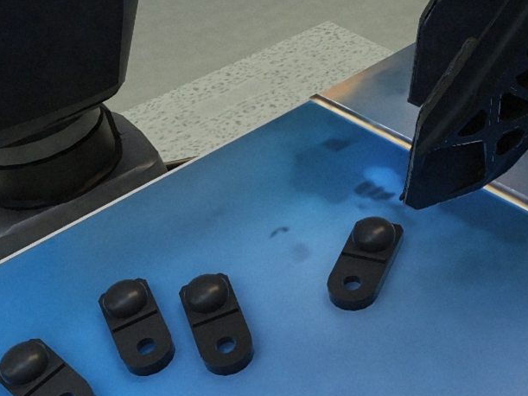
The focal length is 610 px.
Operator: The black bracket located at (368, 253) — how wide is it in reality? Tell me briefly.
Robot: In reality, the black bracket located at (368, 253) is 2 centimetres wide.
